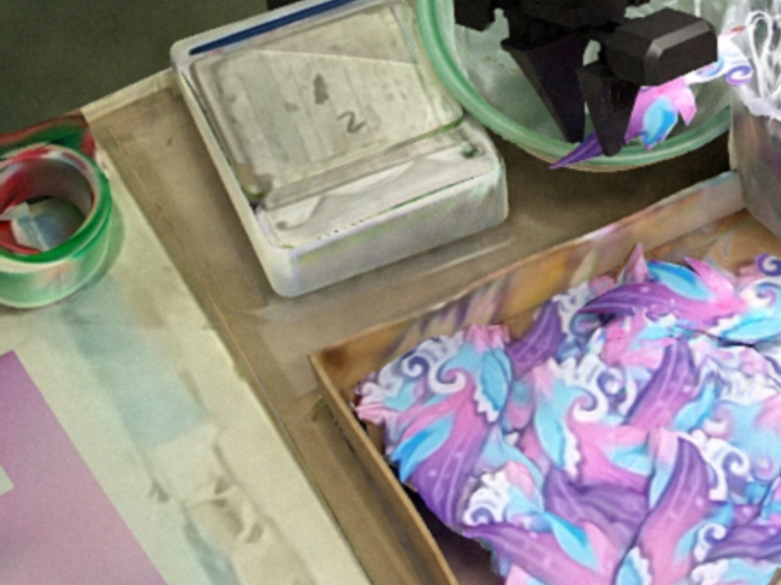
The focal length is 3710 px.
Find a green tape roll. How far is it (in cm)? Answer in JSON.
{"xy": [24, 174], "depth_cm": 259.7}
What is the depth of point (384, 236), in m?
2.560
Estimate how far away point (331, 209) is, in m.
2.539
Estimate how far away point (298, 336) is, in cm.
256.3
